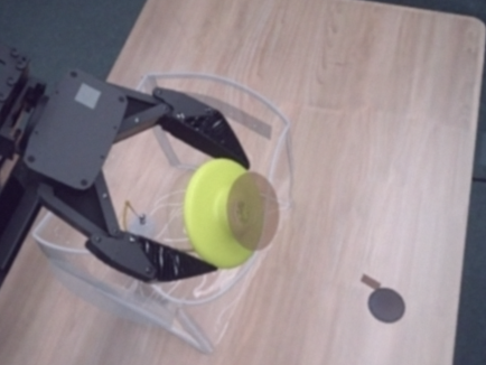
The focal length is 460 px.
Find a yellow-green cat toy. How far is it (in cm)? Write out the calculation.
Location: (212, 195)
Endpoints: (171, 190), (274, 236)
Size in the image = sqrt((274 - 171)^2 + (236 - 190)^2) = 113 px
Actual size ≈ 8.9 cm
Distance from the camera = focal length * actual size / size in the image = 460 * 8.9 / 113 = 36.2 cm
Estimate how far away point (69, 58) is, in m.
1.748
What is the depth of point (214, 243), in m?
0.346
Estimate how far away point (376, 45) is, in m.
0.785
